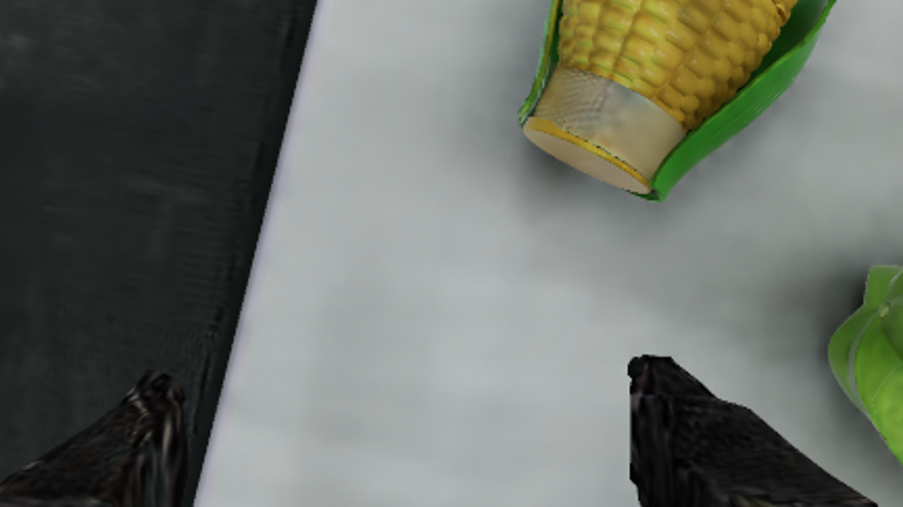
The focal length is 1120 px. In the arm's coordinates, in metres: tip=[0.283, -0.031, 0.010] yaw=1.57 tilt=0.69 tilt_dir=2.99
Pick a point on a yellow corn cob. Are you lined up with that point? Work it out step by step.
Yellow corn cob: pixel (616, 117)
Spot straight below the gripper: (348, 304)
Error right in the picture ≈ 0.043 m
Error up in the picture ≈ 0.035 m
Picture right, in the arm's axes = (cos(yaw), sin(yaw)) = (cos(1.57), sin(1.57)) = (0.001, 1.000)
Picture up, in the arm's axes = (-sin(yaw), cos(yaw)) = (-1.000, 0.001)
Move = error right × picture right + error up × picture up = 0.043 × (0.001, 1.000) + 0.035 × (-1.000, 0.001) = (-0.035, 0.043) m
New position = tip + move = (0.283, -0.031) + (-0.035, 0.043) = (0.248, 0.012) m
Distance to move = √((-0.035)² + 0.043²) = 0.055 m
Lined up (within 0.02 m)? 0.055 ≥ 0.02, so no
